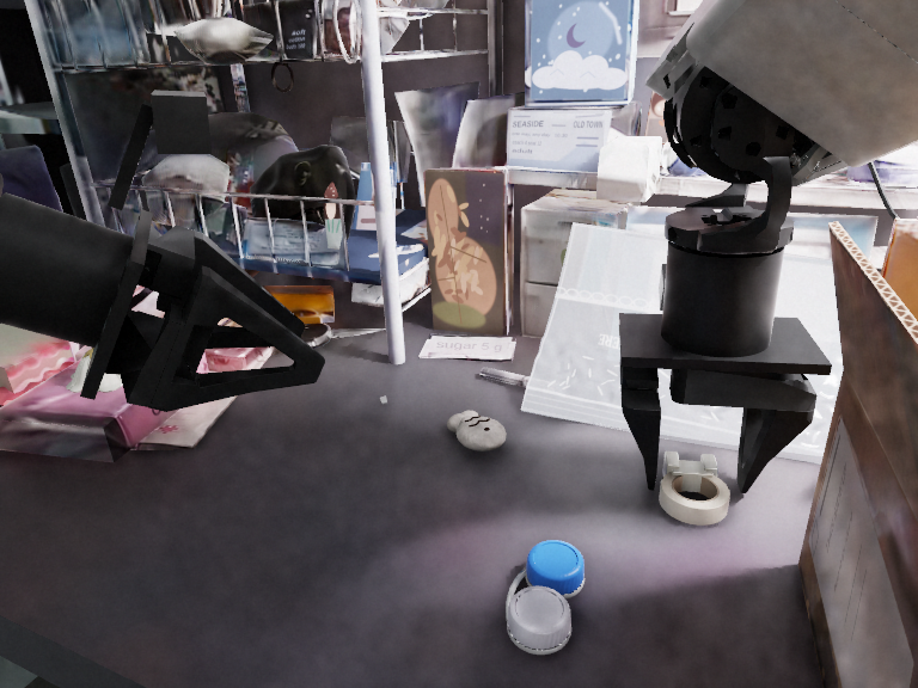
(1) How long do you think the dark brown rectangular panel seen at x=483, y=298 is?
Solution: 15.6 centimeters
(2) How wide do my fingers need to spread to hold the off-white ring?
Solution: 4.0 centimeters
